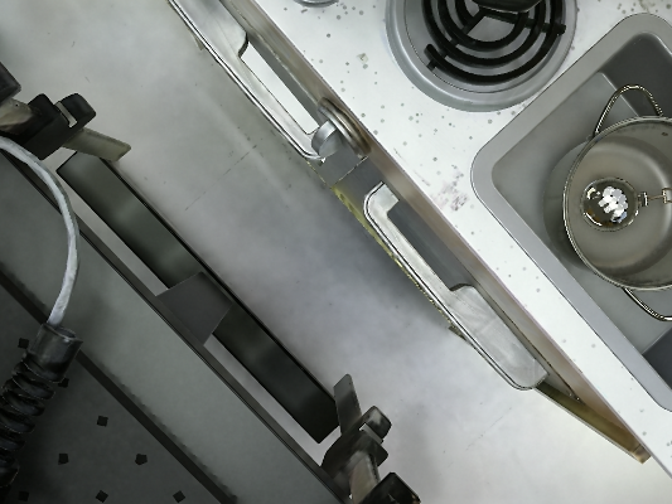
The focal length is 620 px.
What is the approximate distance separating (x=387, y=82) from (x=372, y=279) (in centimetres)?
60.2

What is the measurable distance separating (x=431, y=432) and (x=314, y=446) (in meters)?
0.197

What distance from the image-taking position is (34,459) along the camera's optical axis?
28.2cm

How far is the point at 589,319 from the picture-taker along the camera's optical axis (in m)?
0.454

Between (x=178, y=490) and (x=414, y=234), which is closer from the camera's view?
(x=178, y=490)

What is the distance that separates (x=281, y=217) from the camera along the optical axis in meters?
1.000

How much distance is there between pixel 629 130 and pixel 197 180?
2.216 ft

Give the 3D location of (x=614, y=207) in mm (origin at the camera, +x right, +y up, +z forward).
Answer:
(229, 37, 513)

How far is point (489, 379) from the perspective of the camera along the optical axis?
103.9 cm

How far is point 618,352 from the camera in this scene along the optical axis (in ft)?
1.500

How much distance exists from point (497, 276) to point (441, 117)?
0.398 ft

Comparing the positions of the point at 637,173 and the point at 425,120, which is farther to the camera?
the point at 637,173

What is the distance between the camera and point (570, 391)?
0.571 m

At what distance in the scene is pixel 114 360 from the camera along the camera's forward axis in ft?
0.968

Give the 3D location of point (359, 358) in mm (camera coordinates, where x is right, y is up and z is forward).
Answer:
(39, -176, 1021)

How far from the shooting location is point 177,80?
0.978 metres

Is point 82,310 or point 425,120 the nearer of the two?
point 82,310

